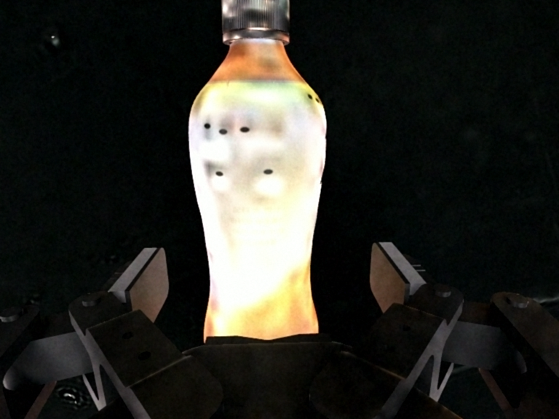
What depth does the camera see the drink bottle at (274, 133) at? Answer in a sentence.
The drink bottle at (274, 133) appears at a camera distance of 148 millimetres.
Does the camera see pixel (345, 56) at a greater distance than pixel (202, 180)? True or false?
True
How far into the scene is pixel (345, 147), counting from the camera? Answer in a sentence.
The camera sees pixel (345, 147) at a depth of 216 millimetres.
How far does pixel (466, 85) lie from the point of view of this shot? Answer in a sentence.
The estimated depth of pixel (466, 85) from the camera is 208 millimetres.
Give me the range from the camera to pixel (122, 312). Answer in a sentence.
Pixel (122, 312) lies at roughly 97 millimetres from the camera.
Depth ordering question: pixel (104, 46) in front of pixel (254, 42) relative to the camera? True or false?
False
